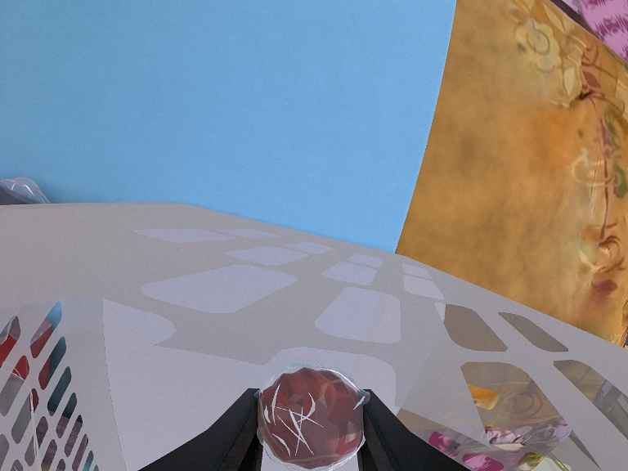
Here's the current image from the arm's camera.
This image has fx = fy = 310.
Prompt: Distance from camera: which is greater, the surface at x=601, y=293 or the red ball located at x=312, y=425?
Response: The surface at x=601, y=293.

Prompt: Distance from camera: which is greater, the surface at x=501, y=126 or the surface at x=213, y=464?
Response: The surface at x=501, y=126.

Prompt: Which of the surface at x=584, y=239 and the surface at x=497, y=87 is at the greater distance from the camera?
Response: The surface at x=584, y=239.

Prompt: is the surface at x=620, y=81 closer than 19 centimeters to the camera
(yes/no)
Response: No.

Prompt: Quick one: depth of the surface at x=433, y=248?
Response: Roughly 37.7 centimeters.

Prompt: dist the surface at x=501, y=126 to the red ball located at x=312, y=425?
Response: Roughly 42.2 centimeters.

